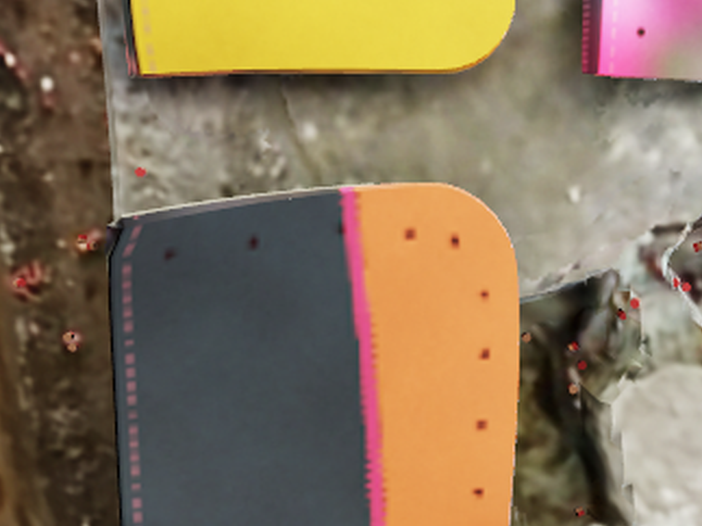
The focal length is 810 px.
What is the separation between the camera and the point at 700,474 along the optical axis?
0.161m

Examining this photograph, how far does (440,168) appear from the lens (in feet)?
0.516

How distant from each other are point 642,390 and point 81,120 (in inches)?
5.28

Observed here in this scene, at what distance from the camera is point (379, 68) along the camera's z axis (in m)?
0.150

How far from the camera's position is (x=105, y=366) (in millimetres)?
192

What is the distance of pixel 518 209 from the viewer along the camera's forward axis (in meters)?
0.158

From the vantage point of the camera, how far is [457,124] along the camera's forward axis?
0.156 meters

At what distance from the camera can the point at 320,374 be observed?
142 millimetres

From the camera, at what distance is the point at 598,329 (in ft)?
0.567

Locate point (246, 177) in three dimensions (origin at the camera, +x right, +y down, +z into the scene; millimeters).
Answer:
(-20, -16, 159)

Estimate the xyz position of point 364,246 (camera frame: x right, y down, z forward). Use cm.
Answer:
(0.2, -0.3, 13.7)

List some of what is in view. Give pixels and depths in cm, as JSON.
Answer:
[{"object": "flat leather panel", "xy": [240, 340], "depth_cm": 14.1}]

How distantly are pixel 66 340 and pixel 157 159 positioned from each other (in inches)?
2.20

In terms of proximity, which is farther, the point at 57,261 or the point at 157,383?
the point at 57,261

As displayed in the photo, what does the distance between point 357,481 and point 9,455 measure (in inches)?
3.83

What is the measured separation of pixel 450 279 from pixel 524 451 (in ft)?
0.195

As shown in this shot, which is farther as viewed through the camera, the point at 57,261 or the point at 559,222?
the point at 57,261
